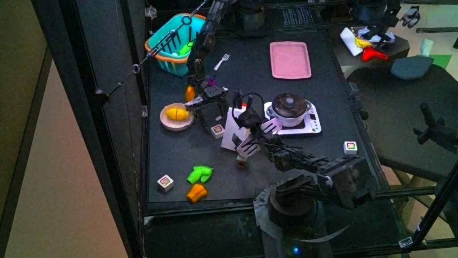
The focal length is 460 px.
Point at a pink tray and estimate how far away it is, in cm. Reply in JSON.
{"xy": [284, 54], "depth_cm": 184.0}
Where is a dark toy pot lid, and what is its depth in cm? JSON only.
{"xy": [283, 103], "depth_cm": 151.6}
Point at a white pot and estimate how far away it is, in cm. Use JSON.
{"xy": [296, 121], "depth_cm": 150.4}
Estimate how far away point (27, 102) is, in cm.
255.1
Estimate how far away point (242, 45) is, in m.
1.886
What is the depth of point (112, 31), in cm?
114.4
